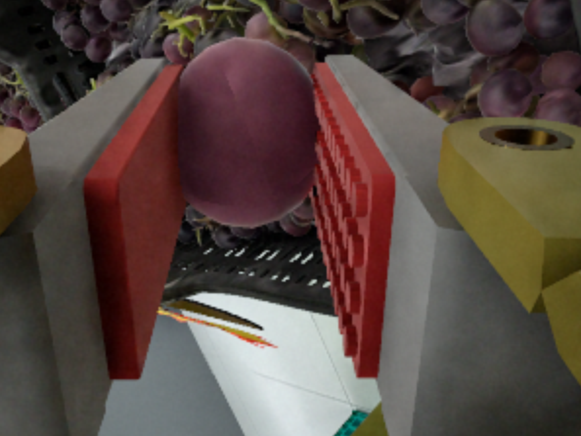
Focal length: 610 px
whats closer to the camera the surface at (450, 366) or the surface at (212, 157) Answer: The surface at (450, 366).
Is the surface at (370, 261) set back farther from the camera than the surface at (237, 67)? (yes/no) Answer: No.
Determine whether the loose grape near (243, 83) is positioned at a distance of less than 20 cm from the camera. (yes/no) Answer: Yes.
